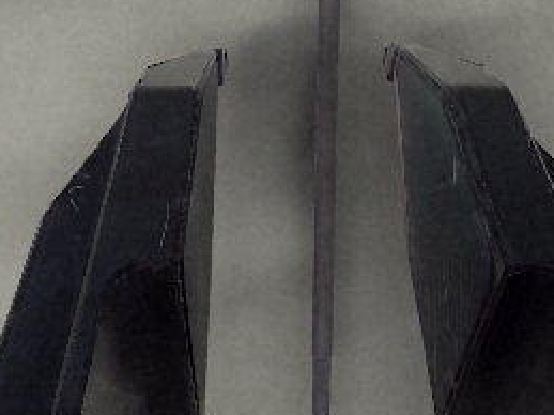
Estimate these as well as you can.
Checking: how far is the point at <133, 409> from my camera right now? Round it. about 7 cm
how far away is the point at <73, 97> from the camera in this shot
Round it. about 11 cm
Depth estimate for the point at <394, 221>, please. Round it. about 12 cm
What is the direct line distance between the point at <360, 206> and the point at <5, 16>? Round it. about 6 cm
